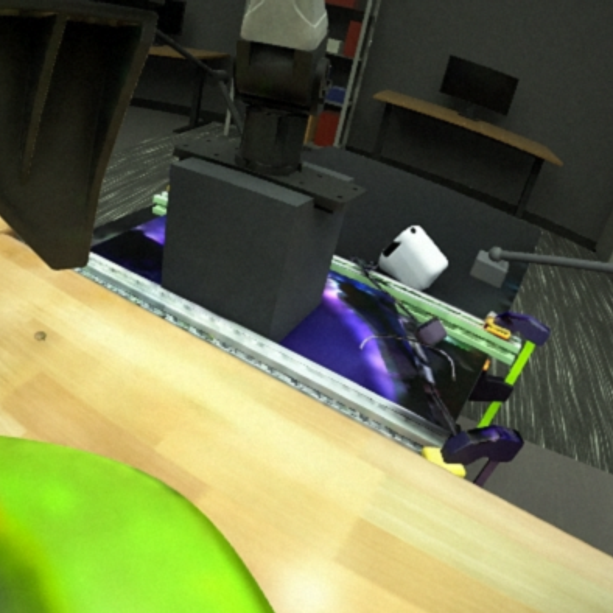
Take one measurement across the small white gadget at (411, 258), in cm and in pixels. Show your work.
True span ~ 8.4 cm
Edge pixels: (393, 241), (434, 281)
Span in pixels = sqrt((434 - 393)**2 + (281 - 241)**2) = 57 px
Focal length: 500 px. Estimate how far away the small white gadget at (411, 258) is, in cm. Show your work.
Depth = focal length * true span / span in pixels = 500 * 8.4 / 57 = 73.7 cm
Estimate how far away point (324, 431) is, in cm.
21.5
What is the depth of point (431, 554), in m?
0.17
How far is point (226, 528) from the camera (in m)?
0.17
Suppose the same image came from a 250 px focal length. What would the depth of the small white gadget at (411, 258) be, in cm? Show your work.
Depth = focal length * true span / span in pixels = 250 * 8.4 / 57 = 36.8 cm
